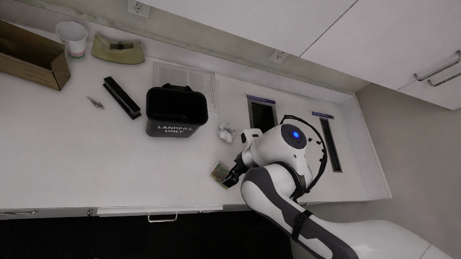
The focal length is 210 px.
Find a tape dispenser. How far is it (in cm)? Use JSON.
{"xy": [129, 54], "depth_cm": 81.3}
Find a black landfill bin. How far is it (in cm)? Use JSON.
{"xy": [164, 109], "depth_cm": 79.3}
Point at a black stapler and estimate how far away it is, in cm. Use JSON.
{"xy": [135, 111], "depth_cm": 72.5}
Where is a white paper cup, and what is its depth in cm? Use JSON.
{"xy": [68, 35], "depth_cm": 72.5}
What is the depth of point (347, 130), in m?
1.310
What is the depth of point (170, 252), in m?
1.401
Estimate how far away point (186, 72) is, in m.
0.953
